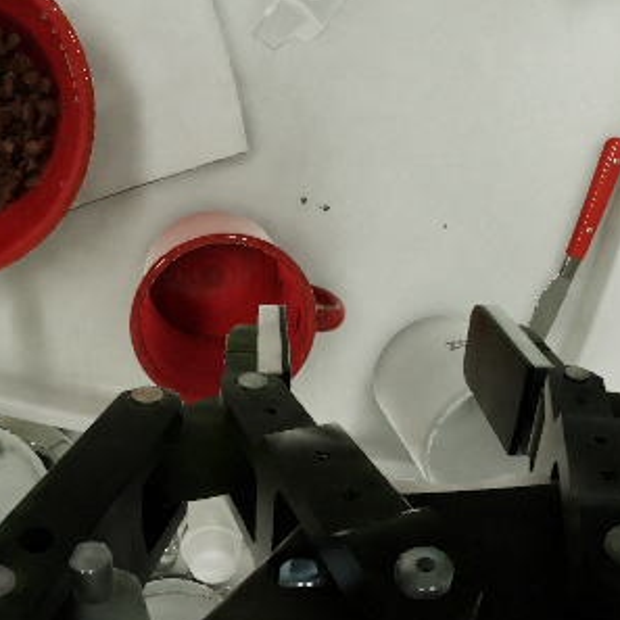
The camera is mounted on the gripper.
**Estimate the distance between the camera and the spot at pixel (376,516). [cm]**
8.1

**Depth to the spot at pixel (176,387), please. [cm]**
32.6

**For this image, determine the depth of the spot at pixel (261,312). [cm]**
15.5

